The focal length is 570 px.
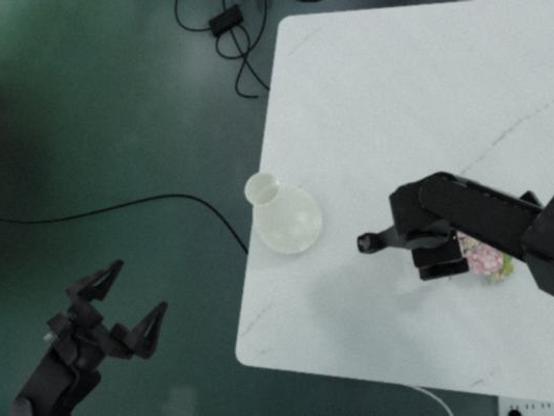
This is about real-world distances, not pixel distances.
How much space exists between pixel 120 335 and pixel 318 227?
358 mm

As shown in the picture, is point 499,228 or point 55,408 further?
point 55,408

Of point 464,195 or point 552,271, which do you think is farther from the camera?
point 464,195

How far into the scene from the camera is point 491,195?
623 millimetres

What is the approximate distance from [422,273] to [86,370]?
49.5 cm

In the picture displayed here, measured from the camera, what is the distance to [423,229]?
700mm

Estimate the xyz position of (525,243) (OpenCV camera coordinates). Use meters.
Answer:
(0.235, 0.034, 0.544)

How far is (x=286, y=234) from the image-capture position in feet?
2.956

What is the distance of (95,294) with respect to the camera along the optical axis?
0.854 meters

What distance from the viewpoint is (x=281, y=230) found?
892mm

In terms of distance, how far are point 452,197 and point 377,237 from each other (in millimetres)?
202

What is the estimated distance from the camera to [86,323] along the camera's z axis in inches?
31.36

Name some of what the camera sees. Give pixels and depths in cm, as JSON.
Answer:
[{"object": "vase", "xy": [299, 216], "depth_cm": 89.3}, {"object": "black charger", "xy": [225, 18], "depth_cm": 210.7}]

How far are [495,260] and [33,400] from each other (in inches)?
27.39

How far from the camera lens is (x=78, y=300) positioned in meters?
0.814

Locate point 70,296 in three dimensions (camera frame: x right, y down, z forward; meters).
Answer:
(-0.302, 0.130, 0.822)

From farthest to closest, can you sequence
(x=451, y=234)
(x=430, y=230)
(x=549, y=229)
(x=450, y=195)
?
(x=451, y=234)
(x=430, y=230)
(x=450, y=195)
(x=549, y=229)

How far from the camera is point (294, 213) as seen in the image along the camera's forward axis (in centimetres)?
88.3
